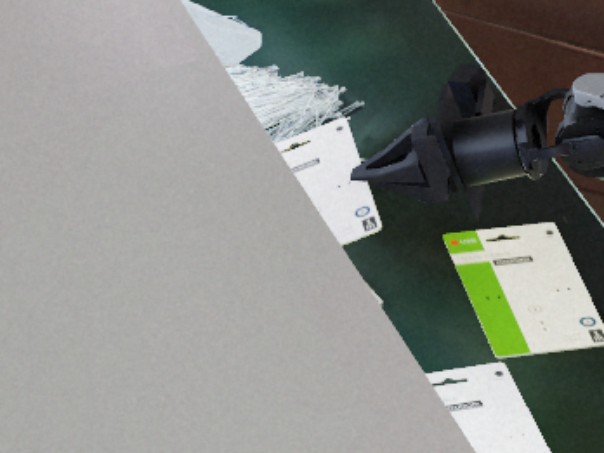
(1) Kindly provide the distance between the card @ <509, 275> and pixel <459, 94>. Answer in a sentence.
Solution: A string stretched from the card @ <509, 275> to pixel <459, 94> would measure 16 cm.
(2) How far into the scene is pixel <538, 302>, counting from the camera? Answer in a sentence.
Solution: Pixel <538, 302> has a depth from the camera of 325 cm.
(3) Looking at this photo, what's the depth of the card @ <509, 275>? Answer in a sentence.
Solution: From the lens, the card @ <509, 275> is about 328 cm away.
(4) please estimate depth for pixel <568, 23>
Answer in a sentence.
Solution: The photo places pixel <568, 23> at a depth of 447 cm.
